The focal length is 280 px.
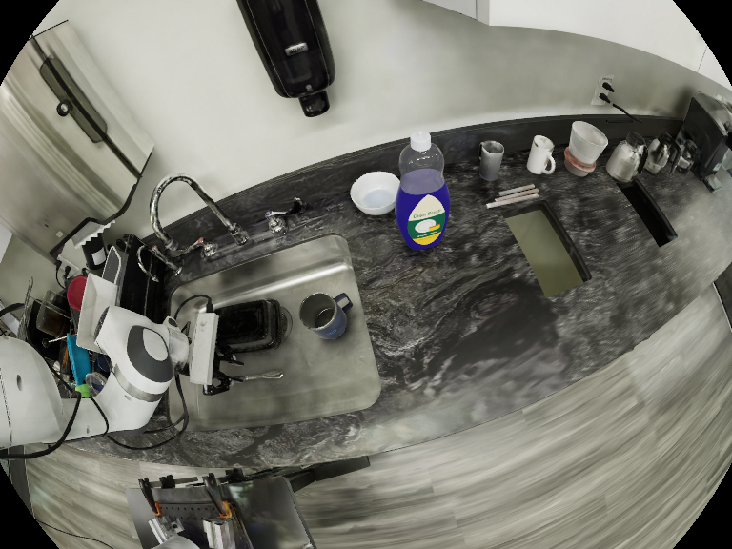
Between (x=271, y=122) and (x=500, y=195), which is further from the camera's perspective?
(x=500, y=195)

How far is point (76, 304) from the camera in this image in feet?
1.435

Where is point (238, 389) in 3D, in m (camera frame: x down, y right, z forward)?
(0.305, -0.338, 0.660)

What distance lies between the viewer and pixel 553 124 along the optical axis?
60.6 cm

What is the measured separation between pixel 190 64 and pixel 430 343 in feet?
2.236

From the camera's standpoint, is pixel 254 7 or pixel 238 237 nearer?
pixel 254 7

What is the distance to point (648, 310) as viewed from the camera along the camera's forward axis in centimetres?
41.8

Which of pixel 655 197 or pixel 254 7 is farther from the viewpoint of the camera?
pixel 655 197

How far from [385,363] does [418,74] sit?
577 mm

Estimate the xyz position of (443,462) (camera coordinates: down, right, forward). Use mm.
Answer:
(863, 356, 1070)

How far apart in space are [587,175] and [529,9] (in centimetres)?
70.1

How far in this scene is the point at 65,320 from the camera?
58.5 cm

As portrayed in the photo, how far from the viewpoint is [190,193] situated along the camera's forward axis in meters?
0.591

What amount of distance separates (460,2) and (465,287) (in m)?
0.476

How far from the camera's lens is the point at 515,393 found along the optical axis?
428 mm

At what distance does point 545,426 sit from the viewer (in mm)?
1037

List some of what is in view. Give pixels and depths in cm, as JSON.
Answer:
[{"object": "faucet spout", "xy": [155, 219], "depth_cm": 40.4}, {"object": "pale thin sticks", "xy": [503, 201], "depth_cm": 60.5}, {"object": "white tapered container", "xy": [587, 149], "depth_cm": 51.5}, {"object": "blue dish soap bottle", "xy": [419, 174], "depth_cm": 39.7}]

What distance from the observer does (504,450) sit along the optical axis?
3.396 feet
